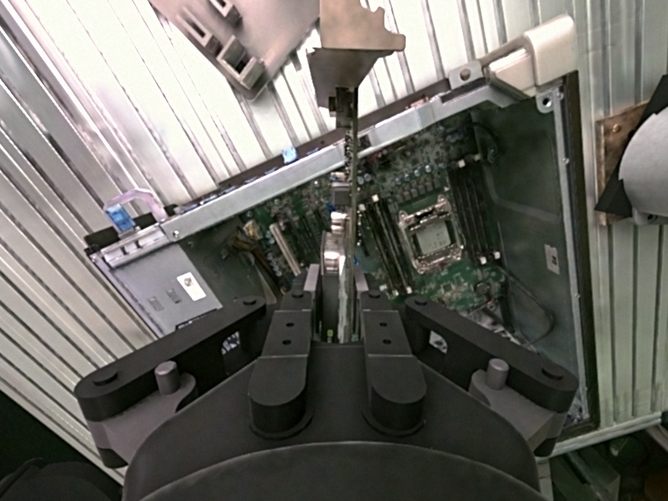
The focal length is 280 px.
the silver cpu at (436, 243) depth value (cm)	39.8
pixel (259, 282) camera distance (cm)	37.8
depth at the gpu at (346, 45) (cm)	6.8
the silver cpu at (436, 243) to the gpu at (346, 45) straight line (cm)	36.2
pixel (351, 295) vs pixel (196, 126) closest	pixel (351, 295)
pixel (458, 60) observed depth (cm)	35.6
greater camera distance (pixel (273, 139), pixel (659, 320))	pixel (659, 320)
